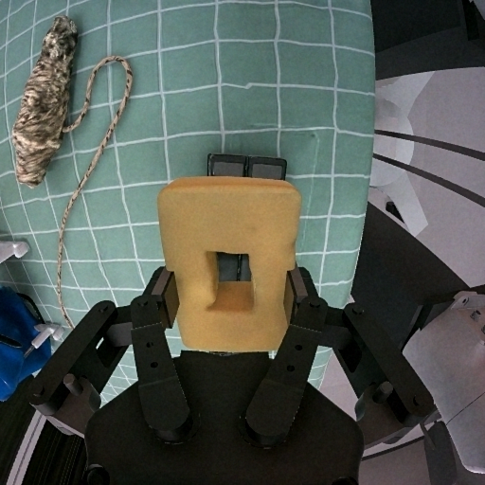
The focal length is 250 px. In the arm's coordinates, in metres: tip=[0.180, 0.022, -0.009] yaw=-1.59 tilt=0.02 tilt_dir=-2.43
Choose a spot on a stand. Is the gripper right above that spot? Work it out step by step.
Stand: pixel (36, 341)
Spot straight below the gripper: (233, 226)
Error right in the picture ≈ -0.292 m
Error up in the picture ≈ -0.162 m
Picture right, in the arm's axes = (cos(yaw), sin(yaw)) = (cos(-1.59), sin(-1.59)) = (-0.019, -1.000)
Picture up, in the arm's axes = (-sin(yaw), cos(yaw)) = (1.000, -0.019)
Move = error right * picture right + error up * picture up = -0.292 * (-0.019, -1.000) + (-0.162) * (1.000, -0.019) = (-0.156, 0.295) m
Target = tip + move = (0.180, 0.022) + (-0.156, 0.295) = (0.024, 0.317) m
Length of the move = sqrt((-0.156)^2 + 0.295^2) = 0.334 m
Lined up (within 0.02 m)? 0.334 >= 0.02, so no
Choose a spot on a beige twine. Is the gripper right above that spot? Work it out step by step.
Beige twine: pixel (116, 116)
Spot straight below the gripper: (233, 226)
Error right in the picture ≈ -0.096 m
Error up in the picture ≈ 0.097 m
Picture right, in the arm's axes = (cos(yaw), sin(yaw)) = (cos(-1.59), sin(-1.59)) = (-0.019, -1.000)
Picture up, in the arm's axes = (-sin(yaw), cos(yaw)) = (1.000, -0.019)
Move = error right * picture right + error up * picture up = -0.096 * (-0.019, -1.000) + 0.097 * (1.000, -0.019) = (0.099, 0.094) m
Target = tip + move = (0.180, 0.022) + (0.099, 0.094) = (0.279, 0.116) m
Length of the move = sqrt(0.099^2 + 0.094^2) = 0.137 m
Lined up (within 0.02 m)? 0.137 >= 0.02, so no
